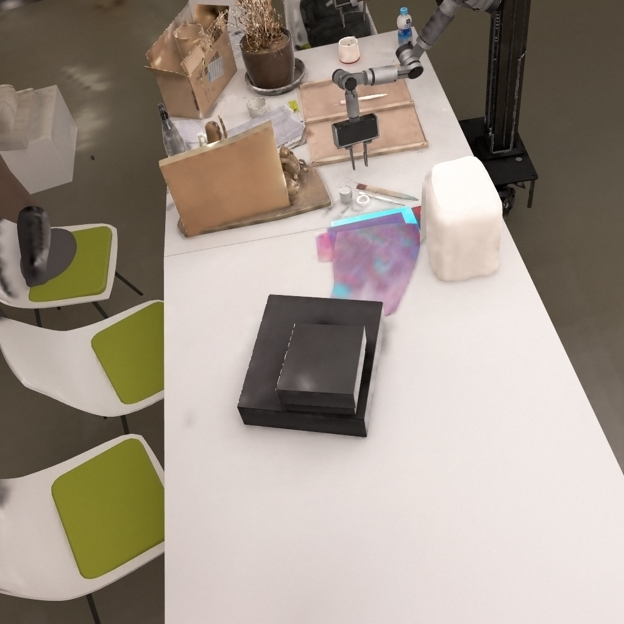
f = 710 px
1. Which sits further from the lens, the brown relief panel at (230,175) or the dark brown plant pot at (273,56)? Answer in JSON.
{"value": "dark brown plant pot"}
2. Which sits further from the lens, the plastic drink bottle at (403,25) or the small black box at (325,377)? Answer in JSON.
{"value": "plastic drink bottle"}
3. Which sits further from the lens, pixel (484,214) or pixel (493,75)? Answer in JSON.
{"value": "pixel (493,75)"}
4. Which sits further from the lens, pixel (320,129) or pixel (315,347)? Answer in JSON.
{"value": "pixel (320,129)"}
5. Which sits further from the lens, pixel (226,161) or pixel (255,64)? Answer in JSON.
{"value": "pixel (255,64)"}
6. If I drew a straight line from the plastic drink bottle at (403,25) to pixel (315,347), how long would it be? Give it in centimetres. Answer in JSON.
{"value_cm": 176}
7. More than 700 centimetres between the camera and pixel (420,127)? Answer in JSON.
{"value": false}
